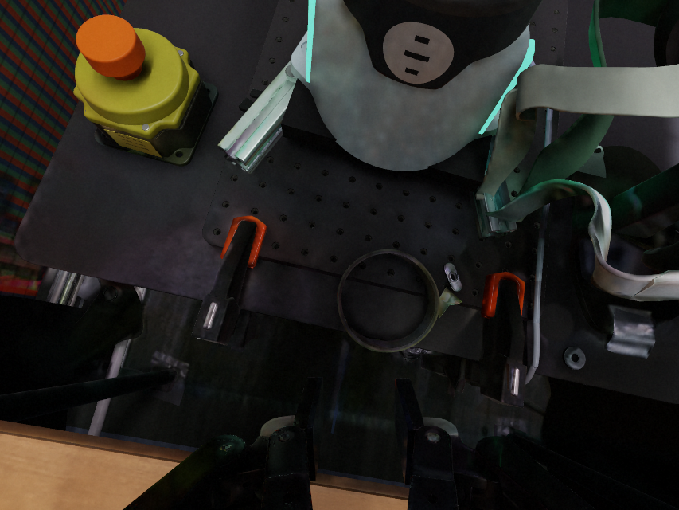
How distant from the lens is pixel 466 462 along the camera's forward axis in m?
0.11

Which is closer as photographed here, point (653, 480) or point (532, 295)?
point (532, 295)

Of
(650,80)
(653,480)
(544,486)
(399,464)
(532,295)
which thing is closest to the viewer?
(544,486)

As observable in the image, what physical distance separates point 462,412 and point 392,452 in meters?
0.24

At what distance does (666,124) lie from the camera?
38.1cm

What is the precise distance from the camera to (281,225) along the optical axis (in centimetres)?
32.0

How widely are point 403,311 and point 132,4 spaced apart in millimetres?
405

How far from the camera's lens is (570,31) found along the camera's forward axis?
1.322 feet

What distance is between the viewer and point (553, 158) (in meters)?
0.27

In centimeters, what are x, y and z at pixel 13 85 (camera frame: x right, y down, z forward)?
(-69.5, -36.2, 81.9)

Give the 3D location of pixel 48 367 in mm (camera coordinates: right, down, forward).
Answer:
(-719, 279, 948)

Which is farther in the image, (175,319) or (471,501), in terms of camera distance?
(175,319)

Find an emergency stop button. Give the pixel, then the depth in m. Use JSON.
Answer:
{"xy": [154, 116], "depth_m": 0.292}

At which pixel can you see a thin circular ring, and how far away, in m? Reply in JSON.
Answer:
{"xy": [413, 339], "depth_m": 0.295}

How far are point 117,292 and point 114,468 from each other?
3.053 feet

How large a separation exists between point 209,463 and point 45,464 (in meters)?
0.25

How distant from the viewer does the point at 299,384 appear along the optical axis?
110.1cm

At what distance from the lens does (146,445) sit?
0.29 metres

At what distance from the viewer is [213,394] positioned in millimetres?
1084
